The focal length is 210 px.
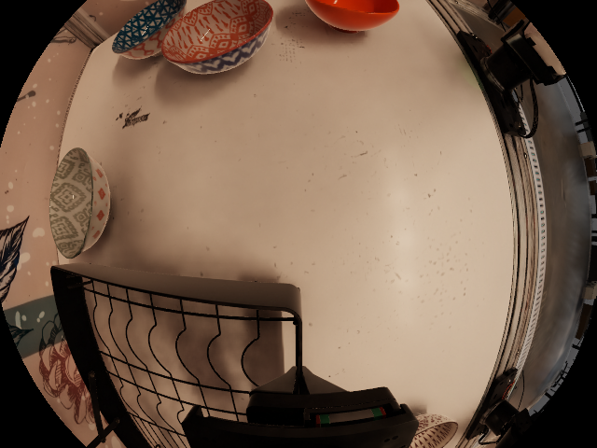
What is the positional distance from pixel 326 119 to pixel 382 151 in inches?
2.45

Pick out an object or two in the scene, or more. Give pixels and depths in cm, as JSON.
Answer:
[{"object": "orange patterned bowl", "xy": [242, 32], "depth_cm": 16.9}, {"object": "black dish rack", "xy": [74, 284], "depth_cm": 14.8}]

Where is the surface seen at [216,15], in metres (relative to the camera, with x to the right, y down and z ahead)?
(-0.095, -0.242, 0.147)

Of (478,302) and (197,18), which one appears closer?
(197,18)

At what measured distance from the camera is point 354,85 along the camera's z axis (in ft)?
0.61

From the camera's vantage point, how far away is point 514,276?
0.607 ft

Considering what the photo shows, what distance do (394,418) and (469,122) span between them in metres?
0.30

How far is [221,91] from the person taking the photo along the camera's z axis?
18.5cm

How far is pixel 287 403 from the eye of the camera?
7.2 centimetres

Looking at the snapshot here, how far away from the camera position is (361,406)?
6.6cm

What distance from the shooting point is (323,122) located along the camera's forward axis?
18.5 cm

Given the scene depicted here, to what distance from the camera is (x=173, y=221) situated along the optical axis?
0.18m

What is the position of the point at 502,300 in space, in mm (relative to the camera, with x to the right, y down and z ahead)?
(286, 107, 185)

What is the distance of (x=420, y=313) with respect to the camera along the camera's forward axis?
0.606 ft

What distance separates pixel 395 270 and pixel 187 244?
201 mm

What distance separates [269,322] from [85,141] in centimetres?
36.3

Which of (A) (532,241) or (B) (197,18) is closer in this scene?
(B) (197,18)
